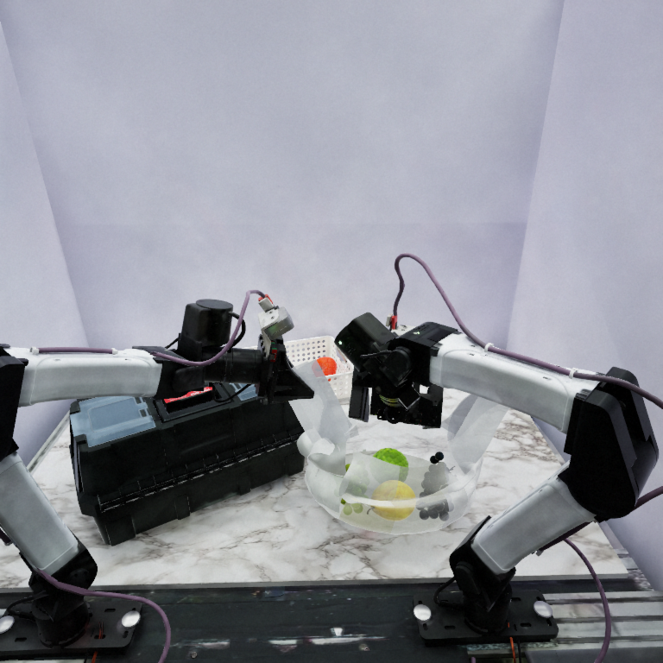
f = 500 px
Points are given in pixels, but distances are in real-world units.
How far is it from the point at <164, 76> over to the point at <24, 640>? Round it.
Around 109 centimetres.
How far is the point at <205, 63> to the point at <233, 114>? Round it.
Around 12 centimetres.
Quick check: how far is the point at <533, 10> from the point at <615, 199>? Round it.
Around 49 centimetres.
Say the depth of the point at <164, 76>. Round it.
Around 111 centimetres.
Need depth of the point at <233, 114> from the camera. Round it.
Around 115 centimetres.
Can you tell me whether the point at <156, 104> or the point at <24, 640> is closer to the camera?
The point at <24, 640>.
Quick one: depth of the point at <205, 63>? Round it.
Around 110 centimetres.
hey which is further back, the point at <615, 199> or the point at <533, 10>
The point at <533, 10>.
